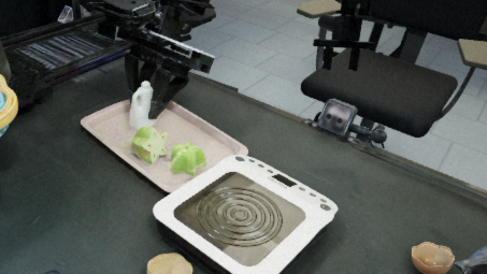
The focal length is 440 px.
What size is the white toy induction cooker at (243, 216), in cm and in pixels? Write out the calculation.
True size ≈ 15.5 cm
Endpoints: (193, 178), (299, 258)
Apparent size = sqrt((299 - 193)^2 + (258 - 178)^2) = 133 px
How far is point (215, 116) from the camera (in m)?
0.700
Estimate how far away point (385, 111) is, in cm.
144.3
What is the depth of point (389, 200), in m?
0.573
